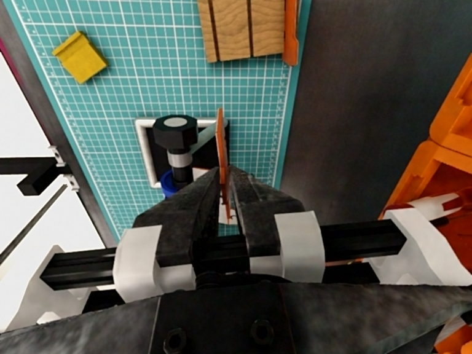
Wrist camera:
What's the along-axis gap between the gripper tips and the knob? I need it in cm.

4.9

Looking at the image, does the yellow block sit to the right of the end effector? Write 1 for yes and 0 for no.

0

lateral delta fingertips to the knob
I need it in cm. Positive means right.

-4.5

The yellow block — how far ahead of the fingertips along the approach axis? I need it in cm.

14.5

